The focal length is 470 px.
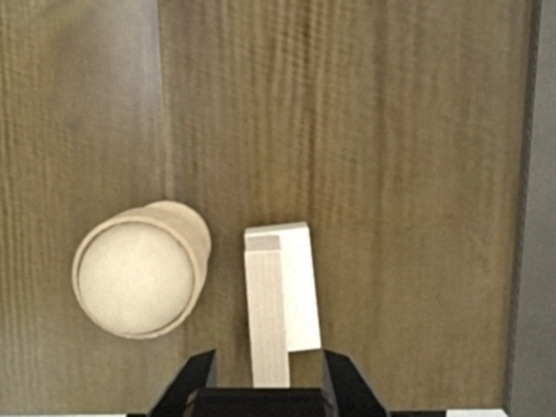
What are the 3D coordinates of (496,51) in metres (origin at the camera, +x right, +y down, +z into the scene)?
(0.102, -0.074, 0.223)

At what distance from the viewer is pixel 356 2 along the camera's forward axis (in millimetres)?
218

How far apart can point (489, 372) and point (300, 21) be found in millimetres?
202

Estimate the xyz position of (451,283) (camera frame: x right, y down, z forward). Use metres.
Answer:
(0.088, 0.038, 0.241)

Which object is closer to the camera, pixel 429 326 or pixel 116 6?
pixel 116 6

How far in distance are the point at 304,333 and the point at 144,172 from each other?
10.9cm

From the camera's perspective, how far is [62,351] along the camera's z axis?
243mm

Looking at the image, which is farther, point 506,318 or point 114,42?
point 506,318

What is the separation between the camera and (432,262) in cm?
23.9

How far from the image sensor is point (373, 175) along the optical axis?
0.759 feet

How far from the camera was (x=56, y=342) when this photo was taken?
242 millimetres

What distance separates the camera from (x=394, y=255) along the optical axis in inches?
9.37

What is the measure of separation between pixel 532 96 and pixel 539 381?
14.2 cm

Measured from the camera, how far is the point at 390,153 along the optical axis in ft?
0.75

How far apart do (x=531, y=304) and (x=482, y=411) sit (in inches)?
37.67

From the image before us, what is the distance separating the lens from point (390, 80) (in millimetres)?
224
